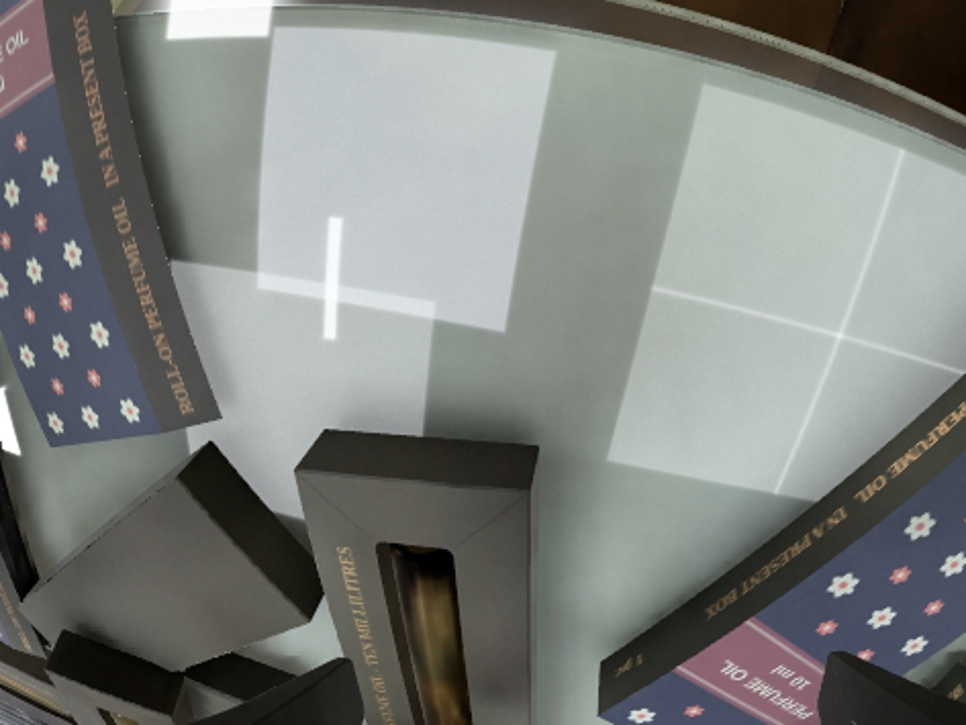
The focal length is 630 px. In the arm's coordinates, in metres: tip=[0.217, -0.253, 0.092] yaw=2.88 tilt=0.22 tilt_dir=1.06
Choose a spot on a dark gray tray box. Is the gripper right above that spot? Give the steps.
Dark gray tray box: at (472, 521)
Going straight down, the gripper lands at: (600, 497)
Error right in the image ≈ -0.029 m
Error up in the image ≈ 0.007 m (measured in the arm's xy plane; from this camera angle, the point appears below the landing spot)
Image right, in the arm's axes = (cos(yaw), sin(yaw)) = (cos(2.88), sin(2.88)) = (-0.966, 0.259)
Image up, in the arm's axes = (-sin(yaw), cos(yaw)) = (-0.259, -0.966)
Move = error right * image right + error up * image up = -0.029 * (-0.966, 0.259) + 0.007 * (-0.259, -0.966) = (0.026, -0.014) m
Target = tip + move = (0.217, -0.253) + (0.026, -0.014) = (0.243, -0.267) m
Length of the move = sqrt(0.026^2 + (-0.014)^2) = 0.030 m
Lined up (within 0.02 m)? 0.030 >= 0.02, so no
